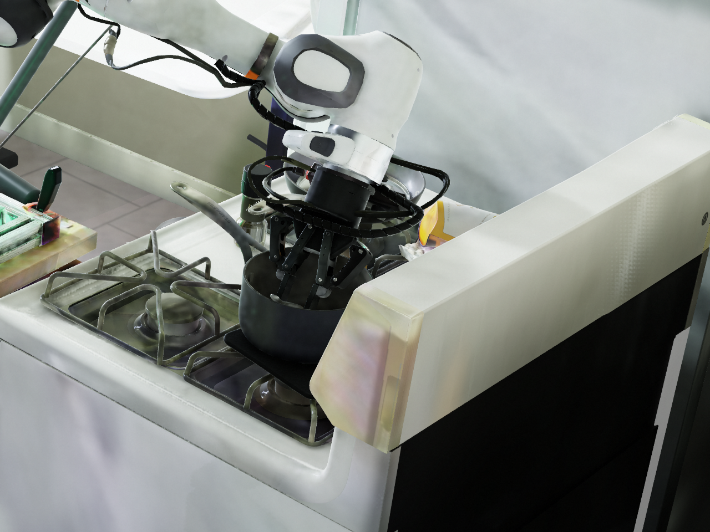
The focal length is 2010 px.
Is pixel x=17, y=420 nearer the camera than pixel x=452, y=344, or is it the reverse?
pixel x=452, y=344

Say how far the grate @ x=156, y=251 is from pixel x=17, y=420. Report lengths in m.
0.29

what is distance of the grate @ x=156, y=251 to the camera
Report lengths in m.
2.68

depth from camera for pixel x=382, y=27
Report lengths in m.
3.03

Please compare pixel x=396, y=266 and pixel x=312, y=429 and say which is nearer to the camera.
pixel x=312, y=429

What's the distance between pixel x=157, y=502 and pixel x=452, y=344, in m?
0.47

Looking at this photo, what's the depth of pixel x=157, y=502, in m?
2.47

What distance separates pixel x=156, y=269 from the camera, in m?
2.64

